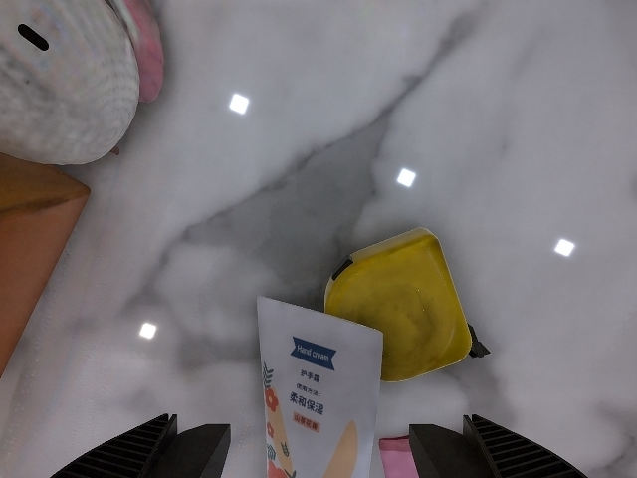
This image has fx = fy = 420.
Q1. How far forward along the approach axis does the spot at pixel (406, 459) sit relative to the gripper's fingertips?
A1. Approximately 1.9cm.

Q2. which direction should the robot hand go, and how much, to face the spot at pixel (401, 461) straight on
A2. 3.7cm to the right and 2.9cm down in the gripper frame.

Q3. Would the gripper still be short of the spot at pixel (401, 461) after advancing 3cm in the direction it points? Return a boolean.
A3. False

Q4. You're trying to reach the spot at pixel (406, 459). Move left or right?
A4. My answer: right.

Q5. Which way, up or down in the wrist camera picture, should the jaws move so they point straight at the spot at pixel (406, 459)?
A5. Go down.

